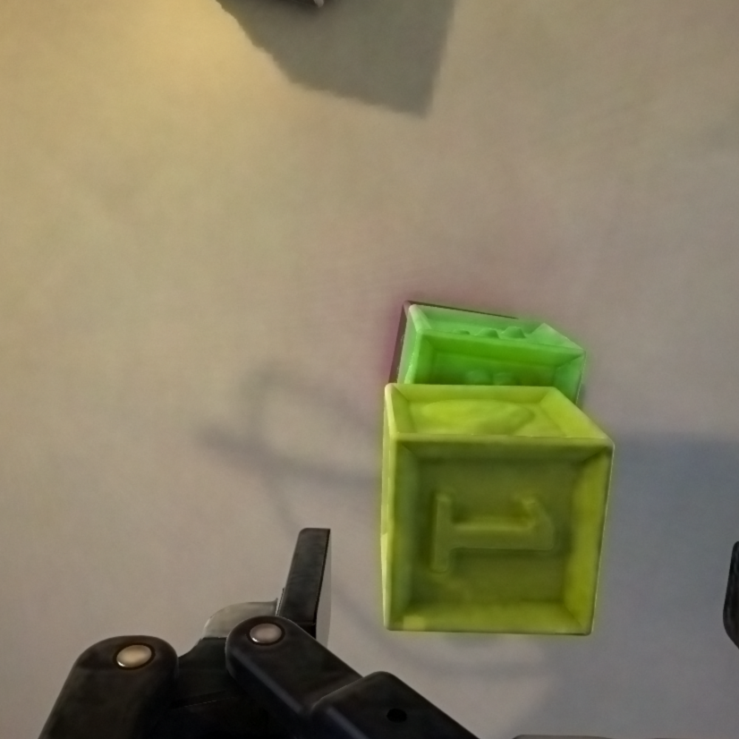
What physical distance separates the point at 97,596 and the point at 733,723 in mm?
339

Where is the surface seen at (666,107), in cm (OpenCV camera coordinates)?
(12.7, -11.2, 30.7)

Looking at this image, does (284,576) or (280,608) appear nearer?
(280,608)

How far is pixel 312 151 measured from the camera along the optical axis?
311mm

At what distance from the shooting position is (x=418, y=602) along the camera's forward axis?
0.603 ft

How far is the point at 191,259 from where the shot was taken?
0.322 m

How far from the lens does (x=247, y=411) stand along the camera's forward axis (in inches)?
13.30

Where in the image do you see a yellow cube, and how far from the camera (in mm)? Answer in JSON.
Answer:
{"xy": [509, 480], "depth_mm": 177}

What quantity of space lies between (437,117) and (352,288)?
83mm

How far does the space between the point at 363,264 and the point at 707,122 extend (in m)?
0.160

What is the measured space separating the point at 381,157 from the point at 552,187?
0.251 feet

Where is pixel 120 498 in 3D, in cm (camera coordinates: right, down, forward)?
(-12.2, 6.3, 34.8)

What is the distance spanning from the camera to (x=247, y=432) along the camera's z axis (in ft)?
1.116

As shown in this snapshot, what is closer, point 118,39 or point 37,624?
point 118,39

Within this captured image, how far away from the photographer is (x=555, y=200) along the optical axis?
31.6 centimetres

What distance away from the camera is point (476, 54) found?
0.302 metres

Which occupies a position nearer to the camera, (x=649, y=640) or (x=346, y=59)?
(x=346, y=59)

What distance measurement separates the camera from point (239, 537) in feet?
1.156
